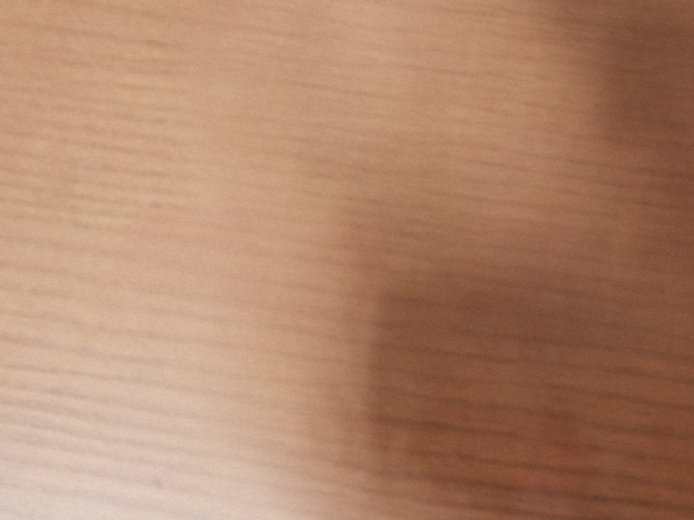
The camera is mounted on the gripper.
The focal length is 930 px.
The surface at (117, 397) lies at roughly 20.3 cm from the camera.
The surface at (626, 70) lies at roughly 21.5 cm from the camera.
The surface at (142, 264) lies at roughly 20.7 cm from the camera.
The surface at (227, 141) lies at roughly 21.2 cm from the camera.
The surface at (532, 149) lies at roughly 21.2 cm from the camera.
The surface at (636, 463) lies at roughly 20.1 cm from the camera.
